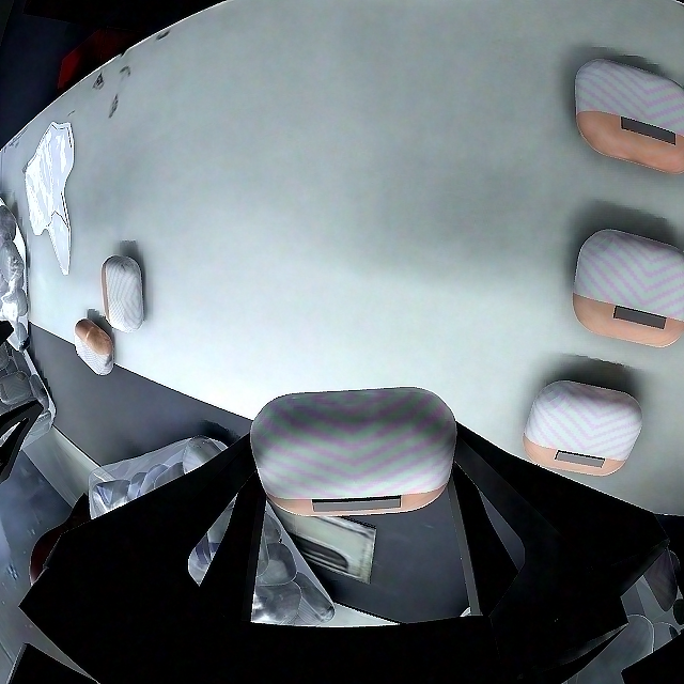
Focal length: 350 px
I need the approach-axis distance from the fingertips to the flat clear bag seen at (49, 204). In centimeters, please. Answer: I'd say 22.9 cm.
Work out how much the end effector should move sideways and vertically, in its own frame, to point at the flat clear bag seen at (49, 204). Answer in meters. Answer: It's 0.340 m to the left and 0.100 m up in the gripper's frame.
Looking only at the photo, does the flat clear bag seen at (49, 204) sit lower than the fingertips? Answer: No.
